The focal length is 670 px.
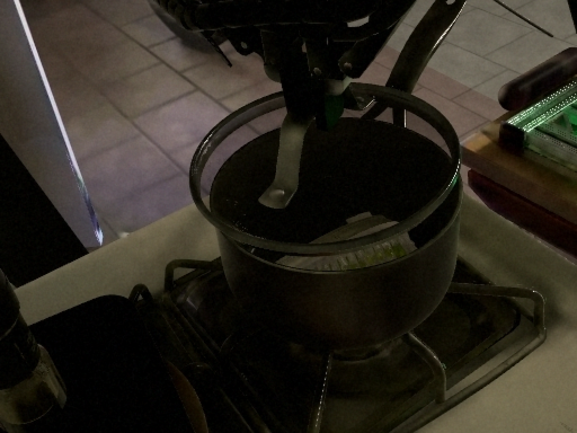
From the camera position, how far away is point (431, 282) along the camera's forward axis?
41.4 centimetres

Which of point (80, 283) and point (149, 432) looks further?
point (80, 283)

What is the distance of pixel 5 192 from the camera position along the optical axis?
966mm

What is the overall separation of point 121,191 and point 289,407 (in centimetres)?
177.9

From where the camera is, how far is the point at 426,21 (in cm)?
55.2

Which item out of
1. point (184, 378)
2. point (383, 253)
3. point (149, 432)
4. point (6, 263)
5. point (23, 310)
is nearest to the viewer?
point (149, 432)

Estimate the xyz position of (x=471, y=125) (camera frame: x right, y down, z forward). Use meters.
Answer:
(0.611, -0.303, 2.247)

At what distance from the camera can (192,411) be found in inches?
16.21

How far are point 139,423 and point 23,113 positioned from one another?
4.702ft

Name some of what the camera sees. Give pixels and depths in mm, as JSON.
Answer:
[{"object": "stove grate", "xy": [429, 417], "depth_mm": 443}]

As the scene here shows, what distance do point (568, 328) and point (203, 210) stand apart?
11.25 inches

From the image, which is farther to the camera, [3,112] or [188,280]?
[3,112]

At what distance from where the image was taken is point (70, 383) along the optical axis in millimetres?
426

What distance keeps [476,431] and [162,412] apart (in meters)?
0.201

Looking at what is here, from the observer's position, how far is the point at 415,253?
15.24 inches

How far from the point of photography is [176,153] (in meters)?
2.292

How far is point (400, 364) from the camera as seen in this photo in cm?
50.3

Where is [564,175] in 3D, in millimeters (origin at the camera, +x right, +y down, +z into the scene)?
(361, -54, 883)
